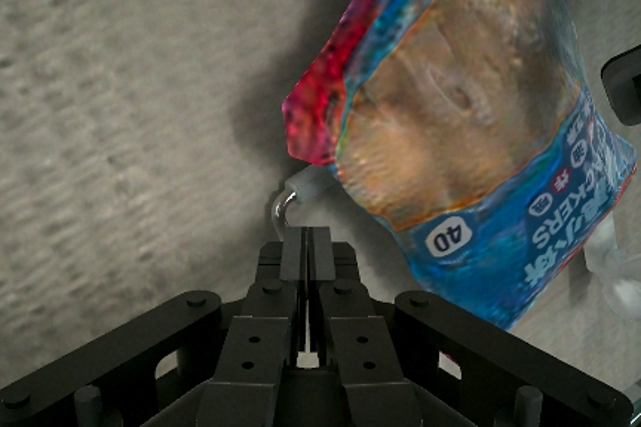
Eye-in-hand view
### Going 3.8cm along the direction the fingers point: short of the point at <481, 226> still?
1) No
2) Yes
1

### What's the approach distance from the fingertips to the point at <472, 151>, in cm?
1.8cm

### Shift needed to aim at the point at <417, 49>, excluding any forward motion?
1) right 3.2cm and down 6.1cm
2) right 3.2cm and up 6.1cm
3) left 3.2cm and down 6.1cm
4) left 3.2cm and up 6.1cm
2

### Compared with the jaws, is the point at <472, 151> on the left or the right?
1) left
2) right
2

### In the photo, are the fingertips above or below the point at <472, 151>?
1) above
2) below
2

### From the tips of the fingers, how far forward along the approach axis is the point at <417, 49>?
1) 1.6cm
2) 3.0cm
1

